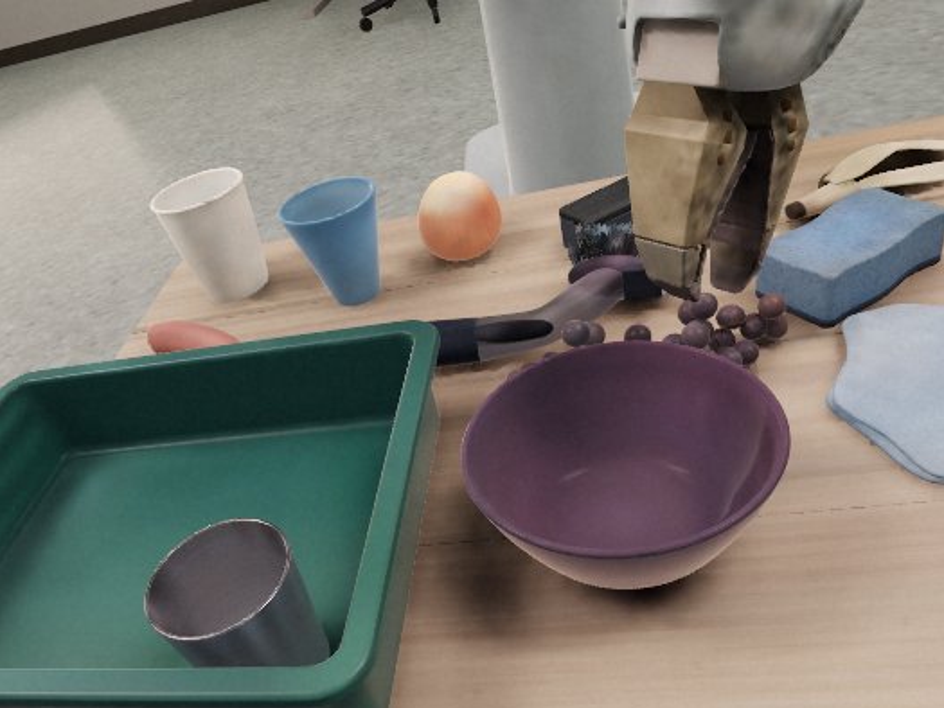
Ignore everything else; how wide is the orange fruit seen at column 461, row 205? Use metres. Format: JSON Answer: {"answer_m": 0.072}
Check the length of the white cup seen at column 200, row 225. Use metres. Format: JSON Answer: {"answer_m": 0.123}
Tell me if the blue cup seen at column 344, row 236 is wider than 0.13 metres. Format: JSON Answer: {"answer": false}
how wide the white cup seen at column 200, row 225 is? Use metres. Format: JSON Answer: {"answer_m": 0.074}
